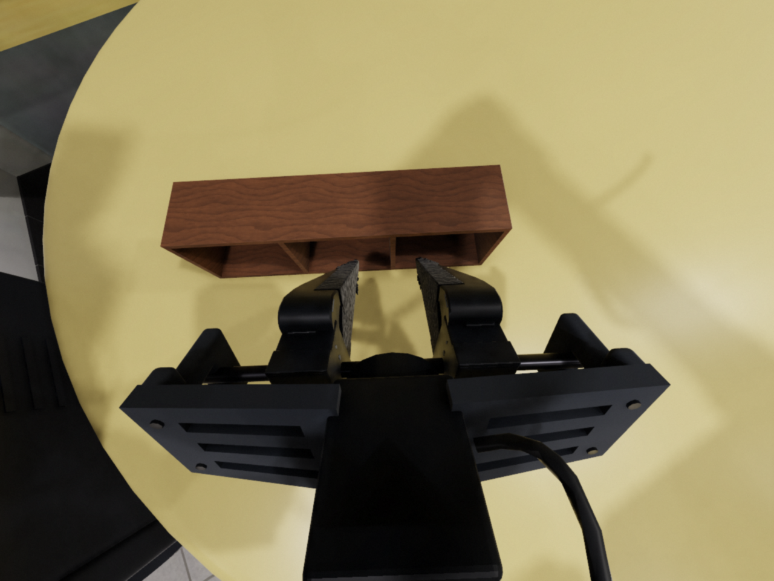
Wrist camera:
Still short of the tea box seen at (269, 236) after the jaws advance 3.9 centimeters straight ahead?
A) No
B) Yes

A

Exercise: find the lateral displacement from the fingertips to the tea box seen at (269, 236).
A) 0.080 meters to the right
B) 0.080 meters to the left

B

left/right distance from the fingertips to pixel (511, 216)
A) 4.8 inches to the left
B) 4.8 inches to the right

B

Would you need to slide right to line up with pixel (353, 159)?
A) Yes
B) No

B

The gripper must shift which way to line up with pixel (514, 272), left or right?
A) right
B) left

A

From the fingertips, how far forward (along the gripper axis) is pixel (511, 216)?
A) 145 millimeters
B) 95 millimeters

B

